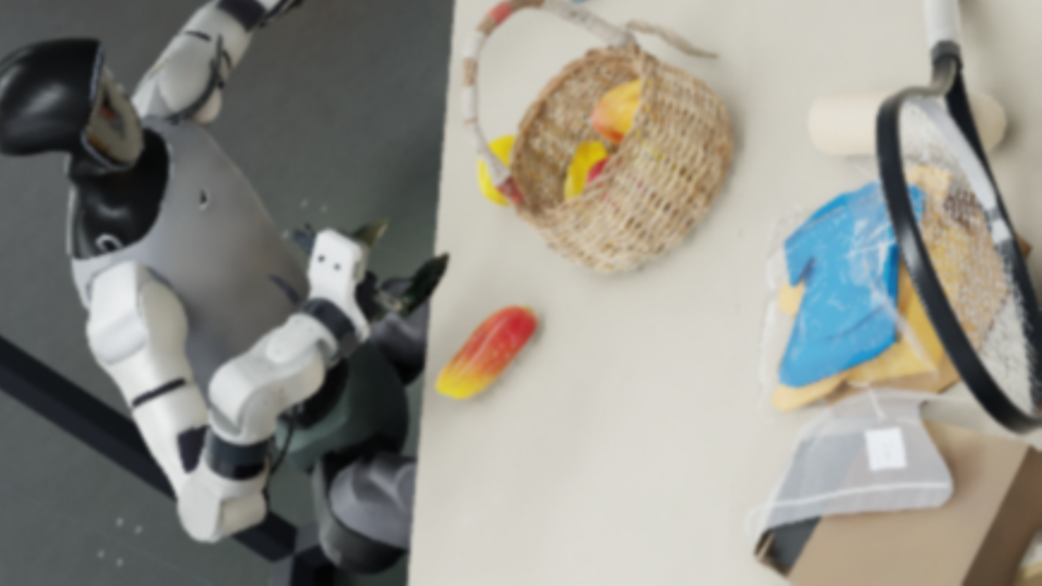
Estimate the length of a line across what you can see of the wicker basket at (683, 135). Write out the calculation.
True size ≈ 26.3 cm
Opposite edges: (461, 103), (727, 173)
Apparent size = √((727 - 461)² + (173 - 103)²) = 275 px
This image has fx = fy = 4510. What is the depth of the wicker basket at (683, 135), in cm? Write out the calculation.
Distance = focal length · true size / apparent size = 4510 · 26.3 / 275 = 431.3 cm
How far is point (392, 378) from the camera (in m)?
4.604
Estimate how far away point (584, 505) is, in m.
4.112
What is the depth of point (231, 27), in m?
4.501
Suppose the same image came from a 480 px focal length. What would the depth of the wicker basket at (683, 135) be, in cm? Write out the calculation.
Distance = focal length · true size / apparent size = 480 · 26.3 / 275 = 45.9 cm
